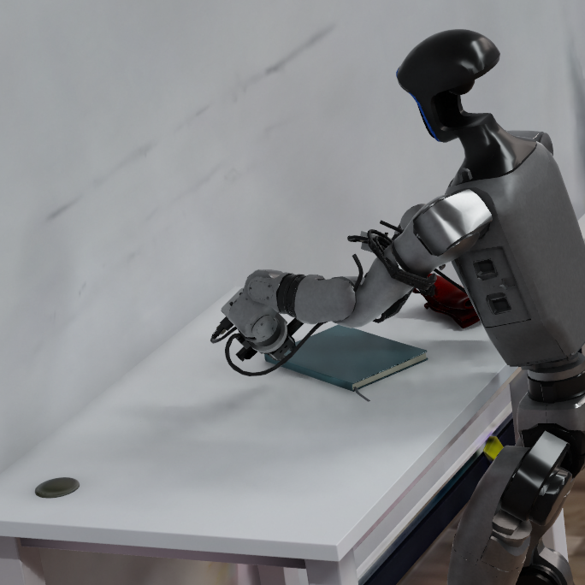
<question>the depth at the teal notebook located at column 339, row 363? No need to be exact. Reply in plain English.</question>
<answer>13 feet from the camera.</answer>
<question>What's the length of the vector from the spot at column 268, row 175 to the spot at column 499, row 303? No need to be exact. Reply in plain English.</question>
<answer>Best guess: 3 feet.</answer>
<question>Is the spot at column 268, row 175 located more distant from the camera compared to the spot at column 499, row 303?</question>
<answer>Yes</answer>
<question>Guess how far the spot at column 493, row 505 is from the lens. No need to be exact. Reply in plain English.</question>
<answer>It's about 12 feet away.</answer>
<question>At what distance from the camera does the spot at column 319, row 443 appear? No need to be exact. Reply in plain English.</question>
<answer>Its depth is about 12 feet.</answer>
